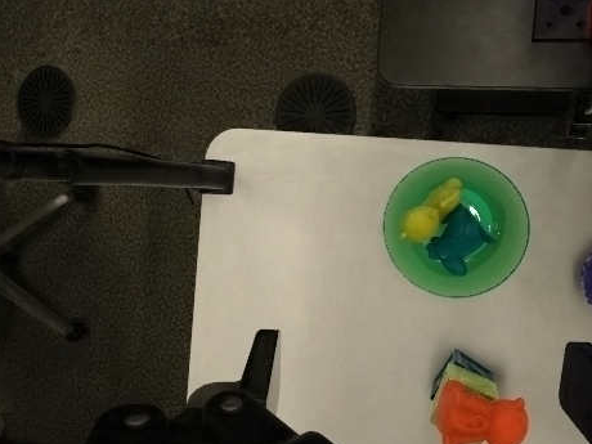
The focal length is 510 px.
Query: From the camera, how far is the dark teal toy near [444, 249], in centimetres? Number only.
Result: 57.4
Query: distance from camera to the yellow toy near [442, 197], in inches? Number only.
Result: 22.3
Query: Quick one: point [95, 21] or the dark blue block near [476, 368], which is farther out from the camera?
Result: point [95, 21]
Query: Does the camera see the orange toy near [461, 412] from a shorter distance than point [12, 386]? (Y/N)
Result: Y
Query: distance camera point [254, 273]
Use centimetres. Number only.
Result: 69.5
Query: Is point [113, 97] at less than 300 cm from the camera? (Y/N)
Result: Y
